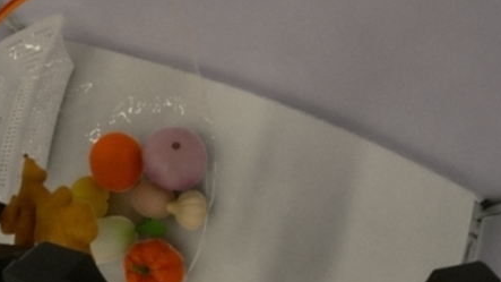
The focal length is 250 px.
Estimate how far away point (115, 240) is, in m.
0.256
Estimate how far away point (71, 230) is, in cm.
16.9
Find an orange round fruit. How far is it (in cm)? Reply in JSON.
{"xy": [124, 161], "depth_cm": 26.5}
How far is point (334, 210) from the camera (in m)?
0.313
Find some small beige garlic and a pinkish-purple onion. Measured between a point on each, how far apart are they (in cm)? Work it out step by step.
Small beige garlic: pixel (191, 210), depth ≈ 27.2 cm
Pinkish-purple onion: pixel (172, 150), depth ≈ 27.1 cm
Offset across the image ≈ 7.0 cm
Depth offset = 27.2 - 27.1 = 0.1 cm
Distance = √(offset across the image² + depth offset²) = √(7.0² + 0.1²) = 7.0 cm
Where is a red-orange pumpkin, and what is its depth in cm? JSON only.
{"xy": [155, 262], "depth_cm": 24.9}
